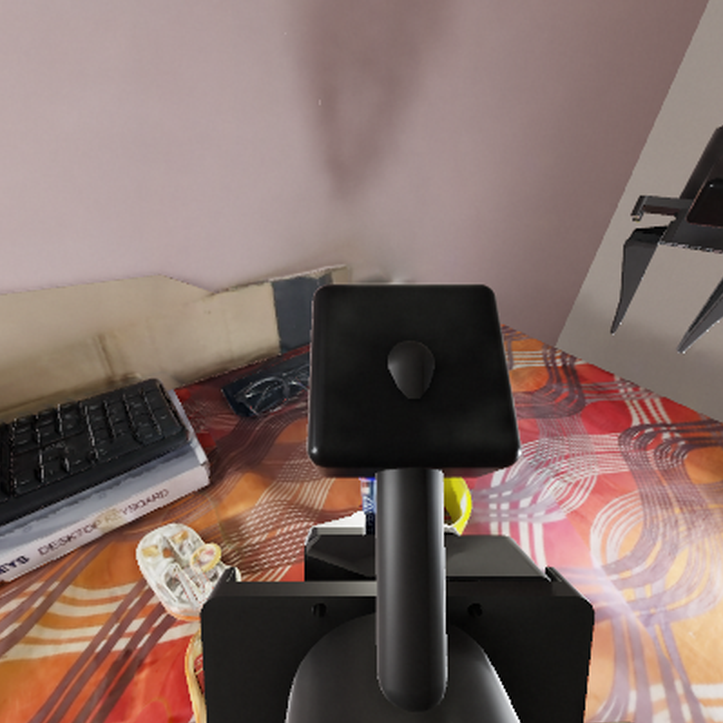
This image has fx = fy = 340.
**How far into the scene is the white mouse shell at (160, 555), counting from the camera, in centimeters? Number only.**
26.1

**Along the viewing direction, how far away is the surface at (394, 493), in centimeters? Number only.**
6.4

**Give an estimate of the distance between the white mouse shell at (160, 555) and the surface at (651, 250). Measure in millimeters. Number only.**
452

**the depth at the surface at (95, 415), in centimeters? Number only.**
35.8

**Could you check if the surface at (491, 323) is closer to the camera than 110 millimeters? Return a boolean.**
true

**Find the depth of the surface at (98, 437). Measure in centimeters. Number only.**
33.1

